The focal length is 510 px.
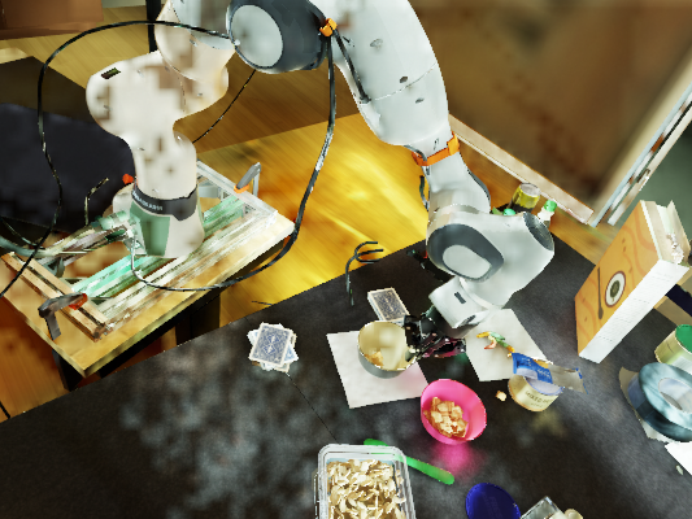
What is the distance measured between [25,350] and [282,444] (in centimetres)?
126.3

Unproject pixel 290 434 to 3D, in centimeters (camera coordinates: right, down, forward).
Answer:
(-9.5, 29.5, 84.9)

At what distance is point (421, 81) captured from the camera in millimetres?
597

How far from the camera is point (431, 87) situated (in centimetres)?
60.8

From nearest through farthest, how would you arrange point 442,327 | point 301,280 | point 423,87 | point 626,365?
point 423,87
point 442,327
point 626,365
point 301,280

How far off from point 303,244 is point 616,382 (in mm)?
1465

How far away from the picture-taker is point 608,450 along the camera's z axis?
3.133 feet

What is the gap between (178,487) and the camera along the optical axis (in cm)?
75.2

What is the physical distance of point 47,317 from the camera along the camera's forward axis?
84.8cm

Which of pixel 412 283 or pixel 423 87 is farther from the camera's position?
pixel 412 283

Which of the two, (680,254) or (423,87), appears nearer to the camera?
(423,87)

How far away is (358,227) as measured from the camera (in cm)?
245.5

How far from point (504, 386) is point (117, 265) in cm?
81.0

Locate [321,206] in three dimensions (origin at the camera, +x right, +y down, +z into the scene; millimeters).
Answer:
(-124, -262, 2514)

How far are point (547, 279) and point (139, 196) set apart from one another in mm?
966

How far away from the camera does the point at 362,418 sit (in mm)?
898

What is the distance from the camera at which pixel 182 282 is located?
1.038m
